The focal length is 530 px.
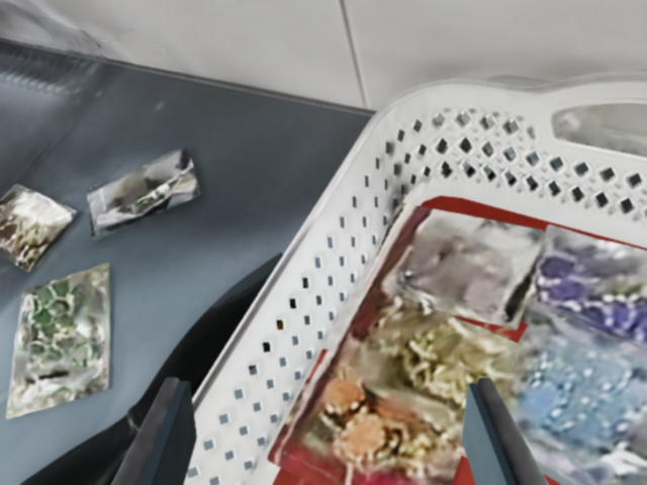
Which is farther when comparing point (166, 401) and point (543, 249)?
point (543, 249)

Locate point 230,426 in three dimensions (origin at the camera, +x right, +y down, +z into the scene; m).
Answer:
(-0.040, 0.079, 0.227)

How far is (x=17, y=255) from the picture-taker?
368 millimetres

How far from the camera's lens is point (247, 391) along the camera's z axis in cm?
23.1

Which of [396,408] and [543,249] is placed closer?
[396,408]

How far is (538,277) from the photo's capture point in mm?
265

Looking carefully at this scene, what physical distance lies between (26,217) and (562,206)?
14.08 inches

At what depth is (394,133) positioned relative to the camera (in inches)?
11.11

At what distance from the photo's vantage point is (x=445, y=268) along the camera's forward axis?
27.7 centimetres

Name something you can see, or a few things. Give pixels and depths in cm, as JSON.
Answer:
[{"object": "white basket", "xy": [536, 112], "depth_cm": 25.8}]

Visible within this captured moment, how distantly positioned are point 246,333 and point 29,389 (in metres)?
0.17

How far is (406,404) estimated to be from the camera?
0.24 meters

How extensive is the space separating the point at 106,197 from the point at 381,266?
20.9cm

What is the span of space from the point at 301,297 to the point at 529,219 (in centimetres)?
13.2

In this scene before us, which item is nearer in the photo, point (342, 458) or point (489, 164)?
point (342, 458)

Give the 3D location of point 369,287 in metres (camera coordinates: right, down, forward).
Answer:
(0.025, 0.024, 0.284)

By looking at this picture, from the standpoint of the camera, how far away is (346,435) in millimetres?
243

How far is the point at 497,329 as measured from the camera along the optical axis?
258 mm
